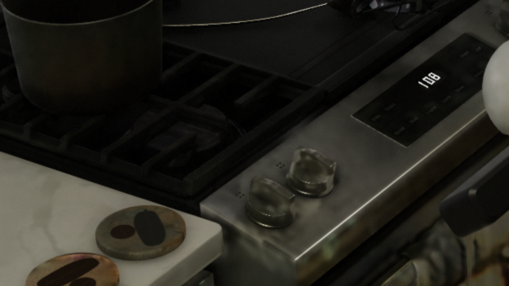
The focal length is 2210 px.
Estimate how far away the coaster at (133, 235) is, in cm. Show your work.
True span ≈ 9.8 cm
Opposite edges: (95, 233), (185, 233)
Span in the image = 185 - 95 = 90 px
Distance = focal length · true span / span in the image = 2210 · 9.8 / 90 = 240.6 cm
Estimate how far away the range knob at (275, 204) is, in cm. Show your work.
True span ≈ 5.3 cm
Opposite edges: (247, 198), (294, 209)
Span in the image = √((294 - 247)² + (209 - 198)²) = 48 px
Distance = focal length · true span / span in the image = 2210 · 5.3 / 48 = 244.0 cm
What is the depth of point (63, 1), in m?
2.661
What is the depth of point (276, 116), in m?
2.532
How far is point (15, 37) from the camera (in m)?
2.535
